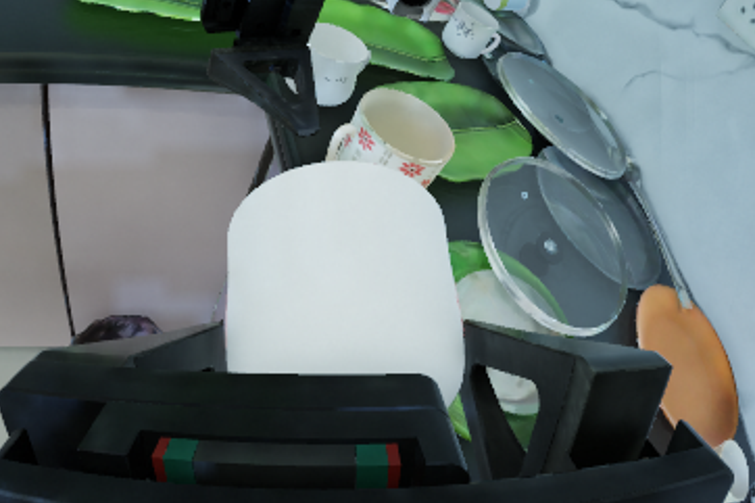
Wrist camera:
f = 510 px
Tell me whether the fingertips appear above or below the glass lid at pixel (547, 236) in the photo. Below.
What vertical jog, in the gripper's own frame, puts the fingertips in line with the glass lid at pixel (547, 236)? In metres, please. 0.05 m down.
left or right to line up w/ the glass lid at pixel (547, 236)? Right.
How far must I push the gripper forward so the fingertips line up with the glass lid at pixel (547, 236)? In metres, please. 0.31 m.
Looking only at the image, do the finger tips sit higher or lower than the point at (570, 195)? Lower.
